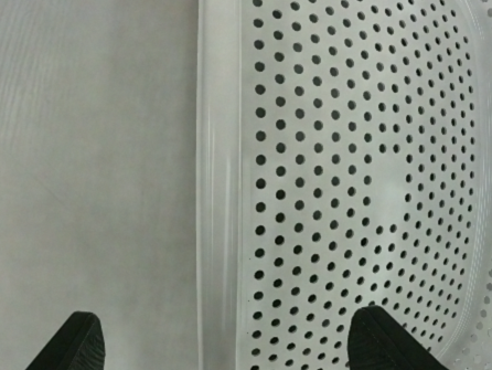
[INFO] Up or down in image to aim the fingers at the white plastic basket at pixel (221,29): up
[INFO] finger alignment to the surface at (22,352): 110 mm left, then 79 mm down
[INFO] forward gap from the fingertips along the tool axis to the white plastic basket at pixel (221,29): 24 mm
